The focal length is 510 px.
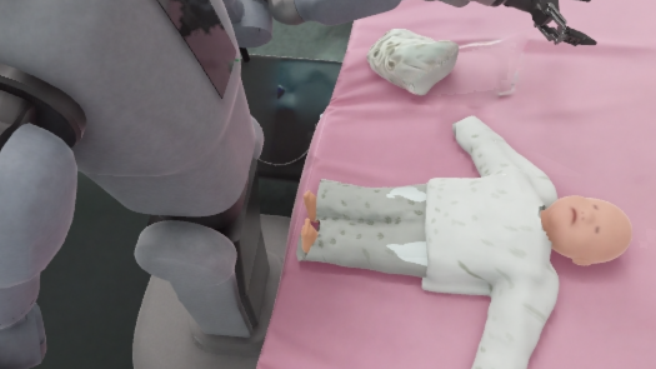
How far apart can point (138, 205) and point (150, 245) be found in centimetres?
6.2

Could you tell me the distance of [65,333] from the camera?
1625 mm

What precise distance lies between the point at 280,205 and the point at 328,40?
813 millimetres

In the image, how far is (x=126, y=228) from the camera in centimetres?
179.8

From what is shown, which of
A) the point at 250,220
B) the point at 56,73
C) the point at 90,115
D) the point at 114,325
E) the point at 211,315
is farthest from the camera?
the point at 114,325

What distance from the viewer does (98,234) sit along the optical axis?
1799 mm

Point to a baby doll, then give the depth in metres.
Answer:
(594, 242), 0.721 metres

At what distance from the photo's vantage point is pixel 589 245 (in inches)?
28.51

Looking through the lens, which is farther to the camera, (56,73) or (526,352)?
(526,352)

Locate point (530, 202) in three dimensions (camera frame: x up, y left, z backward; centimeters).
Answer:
(-2.7, -31.1, -76.4)

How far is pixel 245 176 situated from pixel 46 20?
1.162 feet

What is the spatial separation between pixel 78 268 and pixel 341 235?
128.1 centimetres

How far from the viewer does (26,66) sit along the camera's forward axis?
388 mm

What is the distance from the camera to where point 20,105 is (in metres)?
0.392

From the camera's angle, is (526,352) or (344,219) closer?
(526,352)

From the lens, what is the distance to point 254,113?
1461 millimetres

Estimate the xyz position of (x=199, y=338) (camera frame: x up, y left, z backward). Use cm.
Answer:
(-36.2, 30.2, -121.2)

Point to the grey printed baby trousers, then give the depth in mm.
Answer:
(355, 225), 823 mm

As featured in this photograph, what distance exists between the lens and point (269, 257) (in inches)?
50.91
